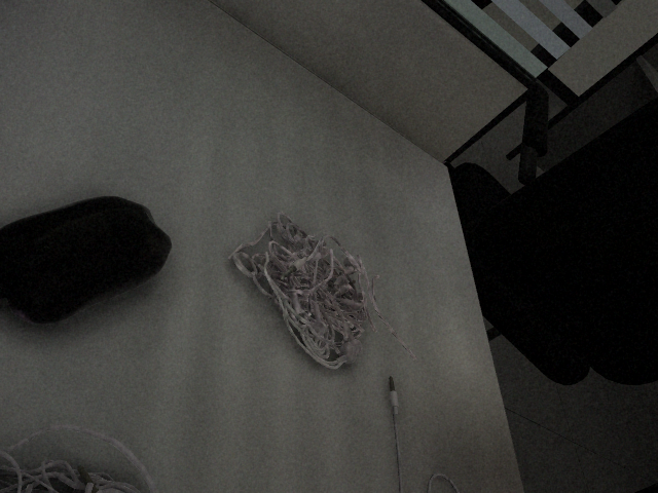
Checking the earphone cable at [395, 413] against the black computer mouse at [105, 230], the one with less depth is the black computer mouse.
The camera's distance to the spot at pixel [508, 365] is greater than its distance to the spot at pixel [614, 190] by 123.4 cm.
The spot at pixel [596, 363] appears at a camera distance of 127.6 cm.
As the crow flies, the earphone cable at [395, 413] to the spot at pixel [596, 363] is 86.5 cm.
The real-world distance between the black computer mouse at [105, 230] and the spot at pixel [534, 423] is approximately 203.0 cm.
